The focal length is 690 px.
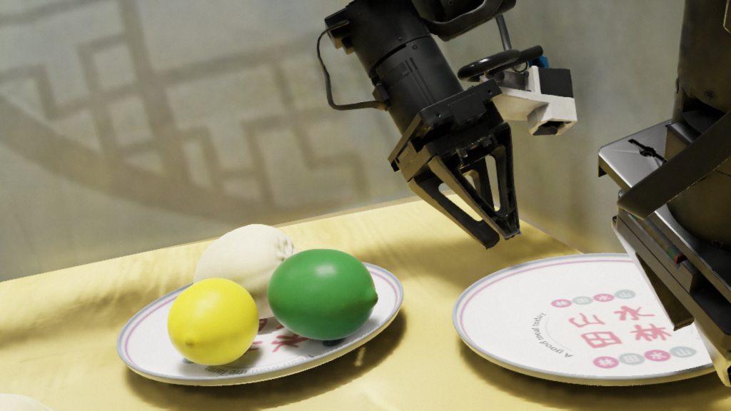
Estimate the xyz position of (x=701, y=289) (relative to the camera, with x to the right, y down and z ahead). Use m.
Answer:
(0.120, 0.030, 0.247)

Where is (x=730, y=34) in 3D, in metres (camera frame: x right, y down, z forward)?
(0.097, -0.045, 0.183)

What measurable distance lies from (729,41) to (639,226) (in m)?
0.095

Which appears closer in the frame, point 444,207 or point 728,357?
point 728,357

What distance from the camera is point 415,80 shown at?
49.7cm

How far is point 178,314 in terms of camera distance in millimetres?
417

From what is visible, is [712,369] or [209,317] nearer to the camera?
[712,369]

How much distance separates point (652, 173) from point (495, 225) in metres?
0.301

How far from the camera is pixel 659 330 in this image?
16.12 inches

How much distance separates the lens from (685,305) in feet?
0.827

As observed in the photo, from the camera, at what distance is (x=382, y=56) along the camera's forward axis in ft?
1.659

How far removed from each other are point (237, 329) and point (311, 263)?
6.0cm

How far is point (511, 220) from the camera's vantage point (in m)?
0.494

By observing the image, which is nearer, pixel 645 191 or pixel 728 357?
pixel 645 191

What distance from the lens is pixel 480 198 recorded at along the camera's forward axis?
485 mm

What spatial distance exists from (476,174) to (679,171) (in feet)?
1.184

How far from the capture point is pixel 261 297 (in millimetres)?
472
